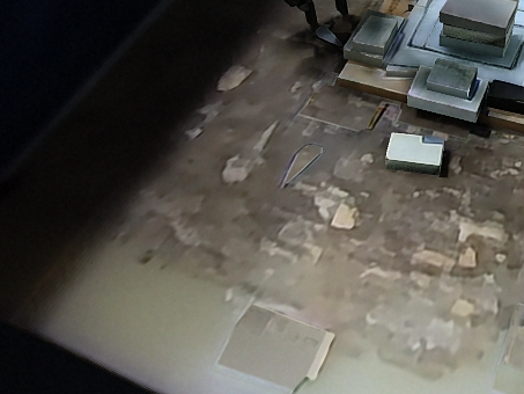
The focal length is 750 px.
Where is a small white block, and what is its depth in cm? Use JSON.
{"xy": [407, 152], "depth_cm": 84.4}
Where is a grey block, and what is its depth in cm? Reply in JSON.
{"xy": [479, 36], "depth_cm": 90.7}
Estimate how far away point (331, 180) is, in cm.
84.9
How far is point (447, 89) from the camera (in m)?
0.871
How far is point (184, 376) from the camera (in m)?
0.705
